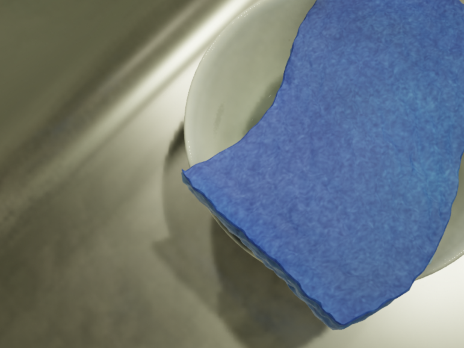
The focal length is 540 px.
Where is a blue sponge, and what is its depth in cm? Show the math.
Pixel: (361, 60)
Opposite edges: (284, 71), (451, 204)
Apparent size = √((451 - 284)² + (204 - 71)²) = 213 px
Real size ≈ 6.6 cm
Distance from the camera = focal length · real size / apparent size = 540 · 6.6 / 213 = 16.7 cm
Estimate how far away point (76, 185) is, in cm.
24.4
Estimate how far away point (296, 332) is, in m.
0.219
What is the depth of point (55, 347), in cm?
22.3
